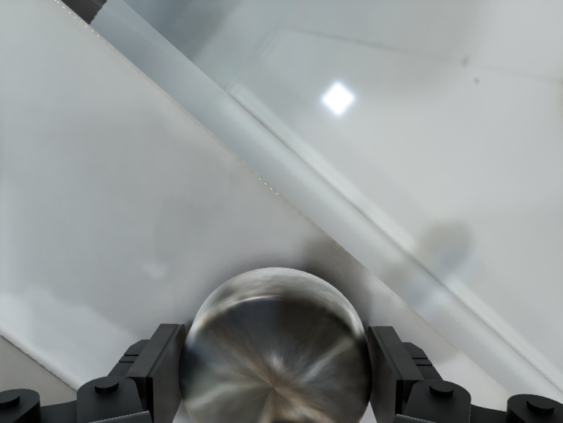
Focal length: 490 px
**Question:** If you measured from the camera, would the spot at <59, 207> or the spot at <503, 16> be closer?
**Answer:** The spot at <59, 207>

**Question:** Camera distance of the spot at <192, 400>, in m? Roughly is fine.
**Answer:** 0.14 metres

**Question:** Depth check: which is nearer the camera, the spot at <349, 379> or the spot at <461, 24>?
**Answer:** The spot at <349, 379>

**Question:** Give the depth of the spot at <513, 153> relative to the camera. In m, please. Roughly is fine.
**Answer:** 0.28 metres

